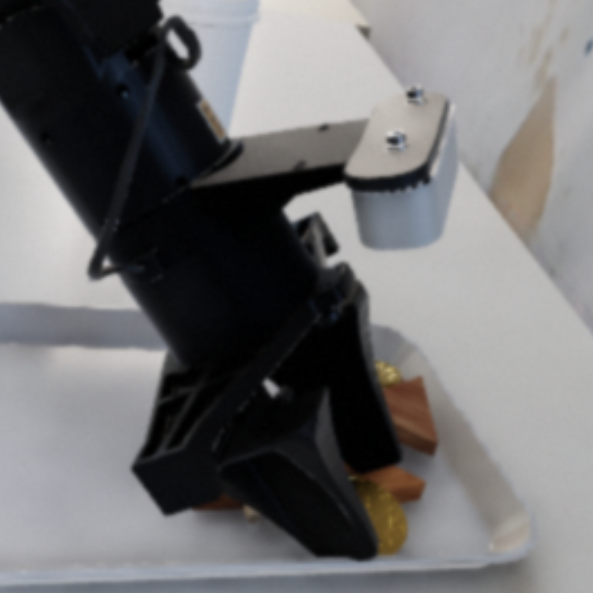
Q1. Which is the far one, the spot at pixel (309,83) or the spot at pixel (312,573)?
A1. The spot at pixel (309,83).

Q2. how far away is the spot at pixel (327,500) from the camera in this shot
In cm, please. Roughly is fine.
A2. 32 cm.

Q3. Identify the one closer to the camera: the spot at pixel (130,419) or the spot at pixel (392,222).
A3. The spot at pixel (392,222).

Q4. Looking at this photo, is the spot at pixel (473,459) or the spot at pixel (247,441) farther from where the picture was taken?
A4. The spot at pixel (473,459).

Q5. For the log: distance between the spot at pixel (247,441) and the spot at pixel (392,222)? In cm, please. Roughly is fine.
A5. 8 cm.

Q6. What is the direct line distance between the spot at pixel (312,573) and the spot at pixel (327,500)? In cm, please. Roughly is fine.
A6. 4 cm.

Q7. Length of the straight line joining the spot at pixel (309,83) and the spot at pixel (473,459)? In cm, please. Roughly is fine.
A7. 64 cm.

